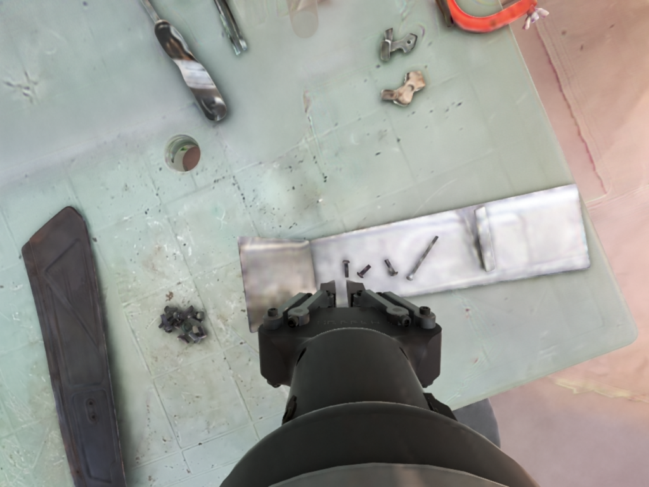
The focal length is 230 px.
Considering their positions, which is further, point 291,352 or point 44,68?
point 44,68

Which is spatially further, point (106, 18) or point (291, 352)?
point (106, 18)

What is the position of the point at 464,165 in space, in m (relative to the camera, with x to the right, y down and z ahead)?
(0.161, -0.090, 0.270)

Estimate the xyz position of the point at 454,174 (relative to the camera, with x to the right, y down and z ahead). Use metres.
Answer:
(0.149, -0.079, 0.270)

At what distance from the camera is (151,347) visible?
0.948 feet

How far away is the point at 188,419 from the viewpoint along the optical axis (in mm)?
288

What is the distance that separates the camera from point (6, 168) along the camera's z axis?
0.954 ft

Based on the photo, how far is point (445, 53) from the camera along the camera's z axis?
267 mm

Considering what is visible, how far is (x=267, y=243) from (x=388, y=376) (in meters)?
0.18

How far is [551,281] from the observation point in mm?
268

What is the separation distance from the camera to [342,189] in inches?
10.83

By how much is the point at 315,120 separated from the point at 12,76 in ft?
1.24

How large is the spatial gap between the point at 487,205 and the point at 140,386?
46.6 centimetres

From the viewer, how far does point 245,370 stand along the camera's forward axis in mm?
285

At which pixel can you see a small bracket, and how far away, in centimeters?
[400,96], 26.7 centimeters

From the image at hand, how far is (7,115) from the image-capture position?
0.950 feet

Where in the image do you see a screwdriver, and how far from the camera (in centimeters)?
(201, 84), 25.8 centimeters

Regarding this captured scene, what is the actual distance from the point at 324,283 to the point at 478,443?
0.16 meters

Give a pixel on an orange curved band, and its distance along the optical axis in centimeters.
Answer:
(502, 16), 25.7 centimeters

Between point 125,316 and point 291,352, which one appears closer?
point 291,352
